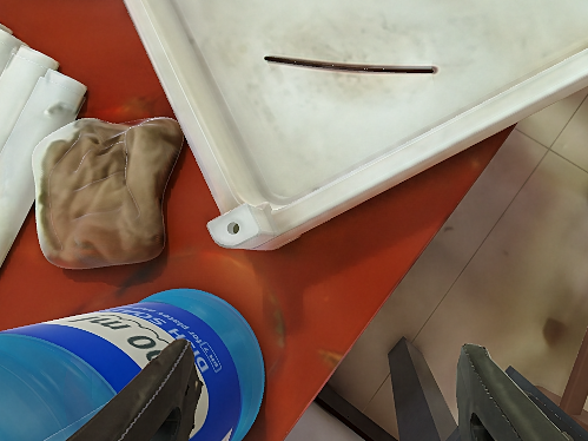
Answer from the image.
the brown rag seen at (99, 214) range from camera = 29.5 cm
Euclidean the surface at (220, 155)–the brown rag seen at (99, 214) = 10.2 cm
closer to viewer the surface at (220, 155) vs the surface at (206, 65) = the surface at (220, 155)
depth at the surface at (475, 209) = 74.1 cm
